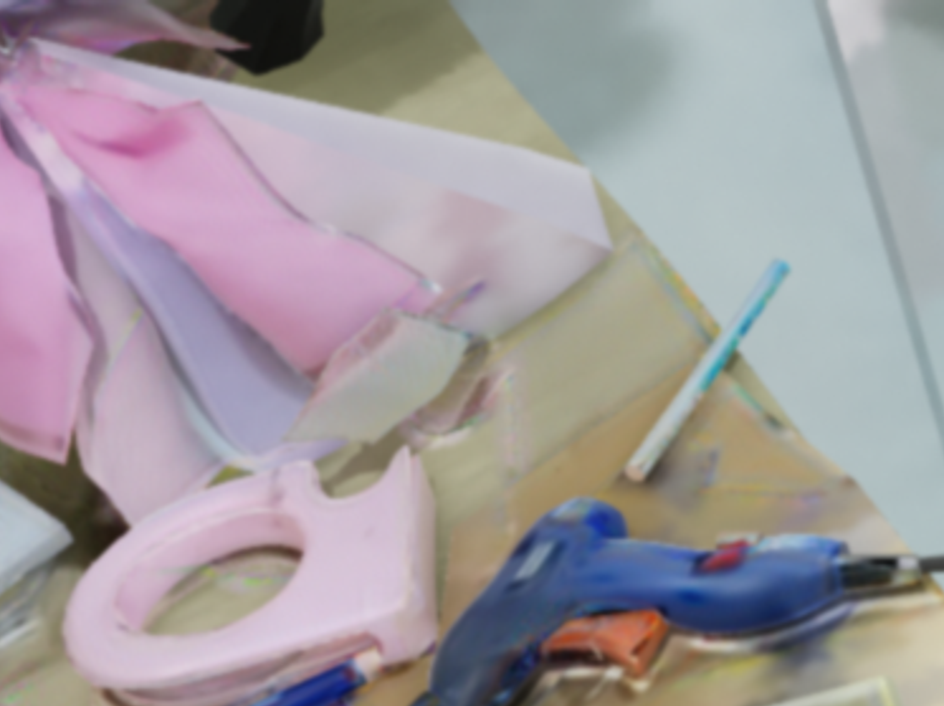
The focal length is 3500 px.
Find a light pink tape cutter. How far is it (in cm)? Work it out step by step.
Position in the image: (304, 633)
Edges: (65, 653), (435, 541)
Size in the image = sqrt((435 - 65)^2 + (653 - 541)^2) = 387 px
Real size ≈ 13.7 cm
Distance = focal length * real size / size in the image = 3500 * 13.7 / 387 = 123.9 cm
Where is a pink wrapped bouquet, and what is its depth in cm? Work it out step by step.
Position in the image: (196, 206)
Edges: (37, 454), (200, 25)
Size in the image = sqrt((200 - 37)^2 + (454 - 25)^2) = 459 px
Real size ≈ 16.5 cm
Distance = focal length * real size / size in the image = 3500 * 16.5 / 459 = 125.8 cm
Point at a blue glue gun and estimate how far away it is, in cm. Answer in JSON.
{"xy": [522, 616], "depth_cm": 116.8}
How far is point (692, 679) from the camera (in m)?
1.154
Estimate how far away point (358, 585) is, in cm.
121.7
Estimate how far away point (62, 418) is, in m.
1.269
